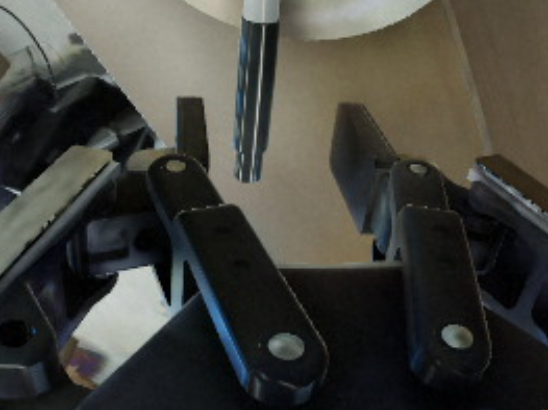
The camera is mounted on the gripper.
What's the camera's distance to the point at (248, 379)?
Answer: It's roughly 3.0 inches from the lens.
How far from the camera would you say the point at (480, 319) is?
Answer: The camera is 3.4 inches from the point at (480, 319).
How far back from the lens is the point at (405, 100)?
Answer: About 9.1 inches.
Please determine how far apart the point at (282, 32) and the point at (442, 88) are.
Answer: Best guess: 2.8 inches.
